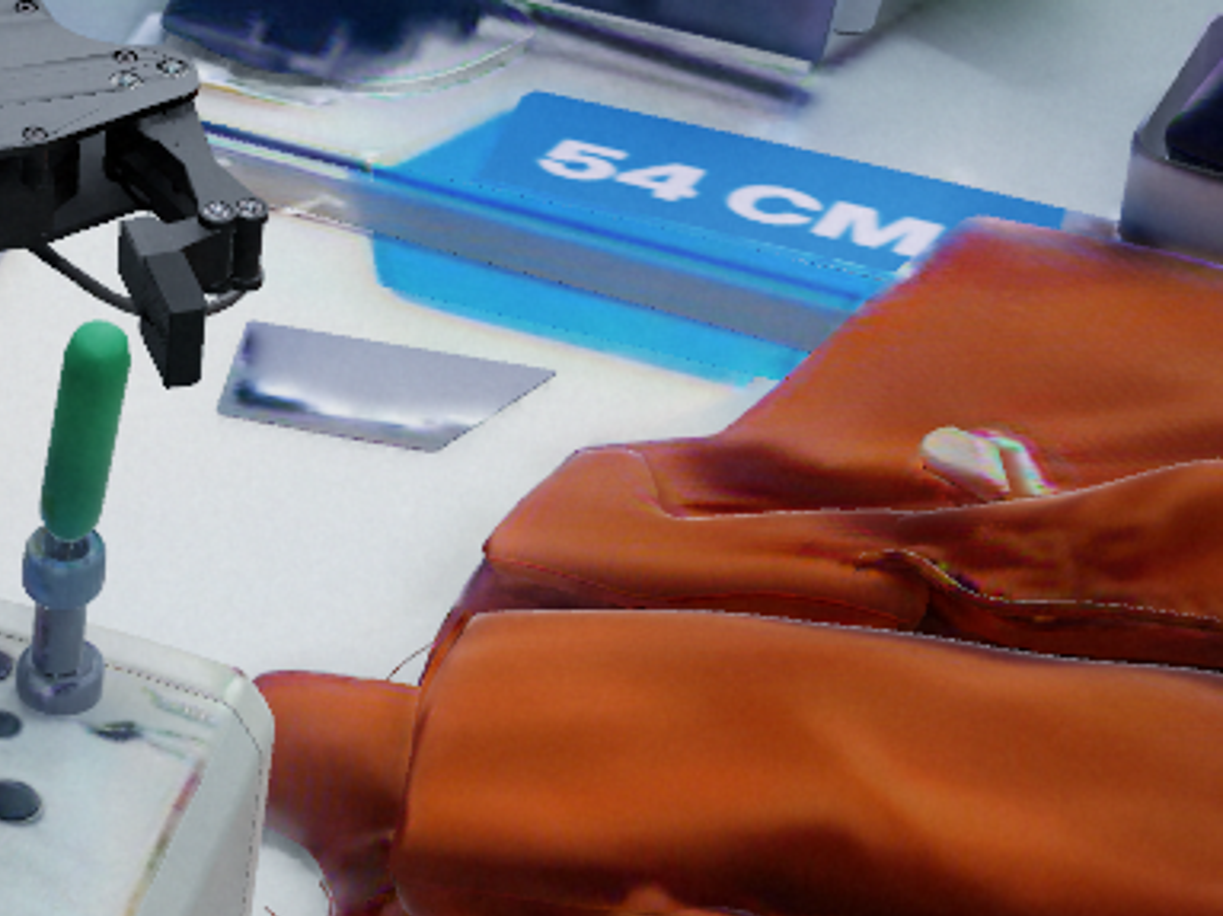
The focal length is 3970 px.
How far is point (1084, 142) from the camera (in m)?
1.376
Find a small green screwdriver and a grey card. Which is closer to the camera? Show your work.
Small green screwdriver: pixel (81, 512), depth ≈ 72.4 cm
Grey card: pixel (419, 387), depth ≈ 122.8 cm
Comparison: 72.4 < 122.8
Answer: small green screwdriver
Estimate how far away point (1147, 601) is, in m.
1.079
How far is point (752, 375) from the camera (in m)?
1.251
